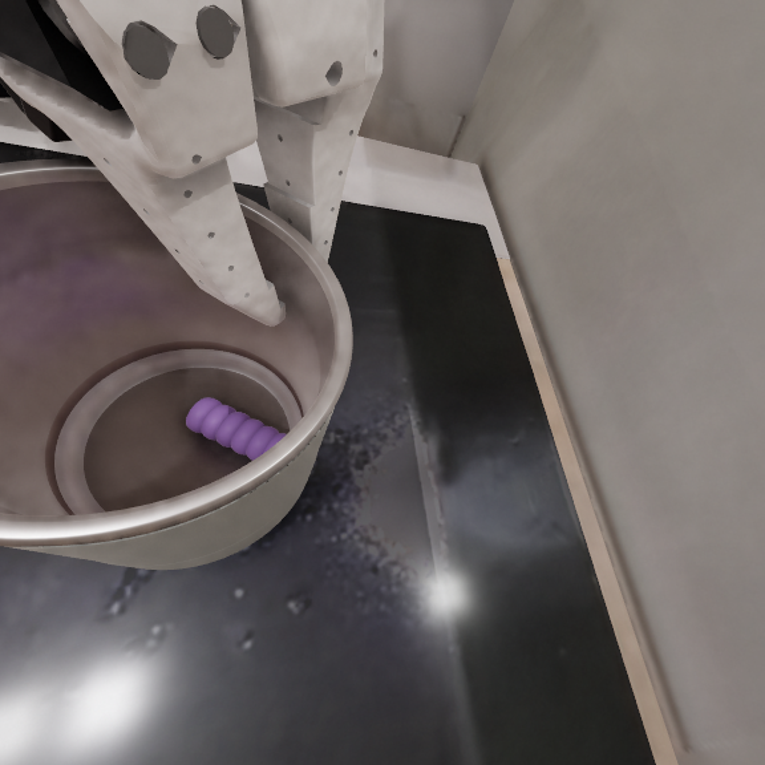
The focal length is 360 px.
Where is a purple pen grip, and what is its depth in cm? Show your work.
Location: (247, 430)
Edges: (225, 447), (242, 413)
Span in pixels = √((242 − 225)² + (447 − 413)²) = 38 px
True span ≈ 1.4 cm
Depth = focal length × true span / span in pixels = 360 × 1.4 / 38 = 13.3 cm
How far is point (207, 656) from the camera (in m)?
0.151
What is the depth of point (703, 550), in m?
0.186
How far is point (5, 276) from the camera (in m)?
0.085
